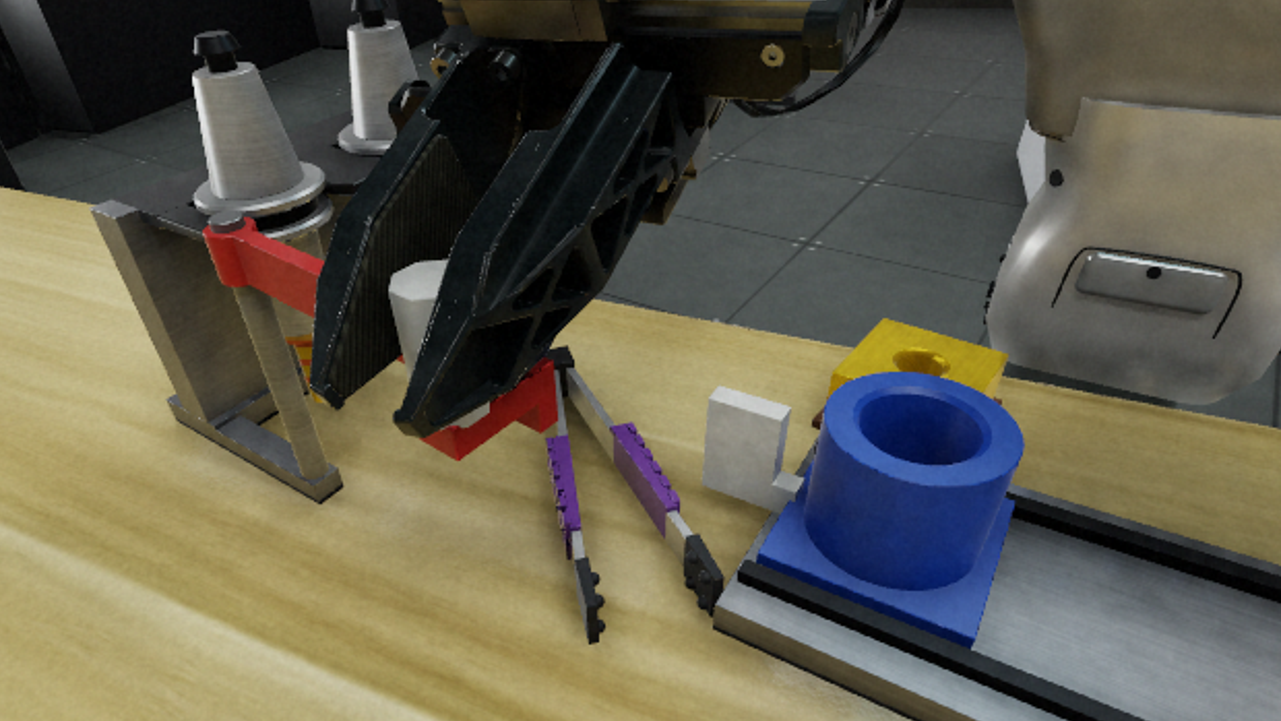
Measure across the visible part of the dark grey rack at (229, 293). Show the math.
True size ≈ 12.8 cm
Edges: (181, 173), (312, 499)
Apparent size = √((312 − 181)² + (499 − 173)²) = 351 px
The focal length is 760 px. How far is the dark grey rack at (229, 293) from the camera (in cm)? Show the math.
Depth = focal length × true size / apparent size = 760 × 12.8 / 351 = 27.7 cm
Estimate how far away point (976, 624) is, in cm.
20.2
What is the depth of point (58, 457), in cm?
32.0
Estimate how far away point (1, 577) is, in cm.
26.8
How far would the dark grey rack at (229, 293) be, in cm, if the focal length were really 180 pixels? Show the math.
Depth = focal length × true size / apparent size = 180 × 12.8 / 351 = 6.6 cm
